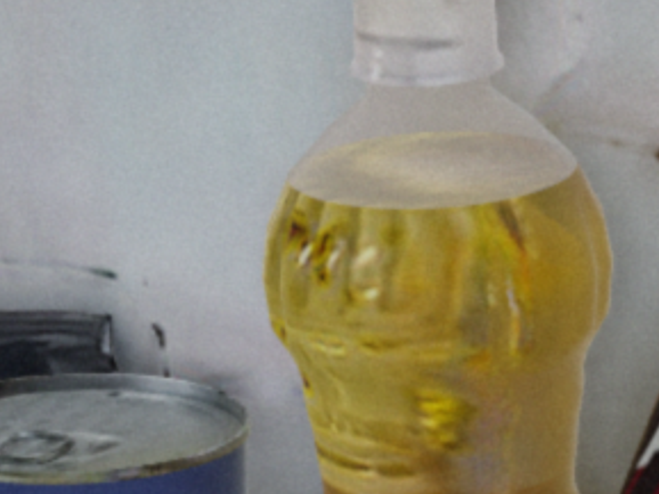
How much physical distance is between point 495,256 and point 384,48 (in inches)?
2.06

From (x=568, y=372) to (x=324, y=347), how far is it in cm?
5.6

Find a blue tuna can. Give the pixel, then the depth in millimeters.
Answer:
[26,481], 994 millimeters

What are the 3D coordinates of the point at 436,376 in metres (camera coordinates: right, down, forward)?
(0.023, 0.028, 0.938)

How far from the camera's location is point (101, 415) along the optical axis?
1.053 metres

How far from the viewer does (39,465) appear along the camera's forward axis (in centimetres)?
101.3

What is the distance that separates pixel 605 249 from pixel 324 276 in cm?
6.5

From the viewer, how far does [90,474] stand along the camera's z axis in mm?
993

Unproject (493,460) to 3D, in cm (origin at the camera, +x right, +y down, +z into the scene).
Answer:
(3.6, 4.7, 95.1)

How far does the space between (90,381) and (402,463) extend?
14.5 cm

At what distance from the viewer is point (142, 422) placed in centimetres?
104.6

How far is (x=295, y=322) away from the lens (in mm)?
949

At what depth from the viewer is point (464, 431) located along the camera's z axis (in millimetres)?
946

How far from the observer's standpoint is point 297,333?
94.9cm

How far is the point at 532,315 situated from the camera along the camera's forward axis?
0.936m
